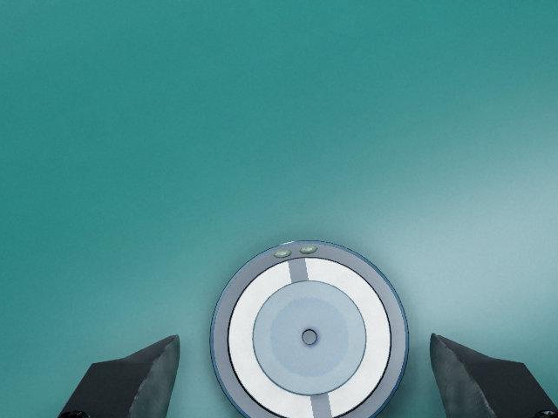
### From the viewpoint of this shot, is pixel [57, 135] under 30 cm away?
yes

### What's the distance to pixel [70, 55] from the camera position? Round it.
22 cm

### What's the depth to pixel [189, 282]? Round it.
20 cm

### How far is pixel [458, 44] from me, looking through this camera? Round it.
21 cm

### Camera-to-pixel [32, 265] range? Round it.
20 cm

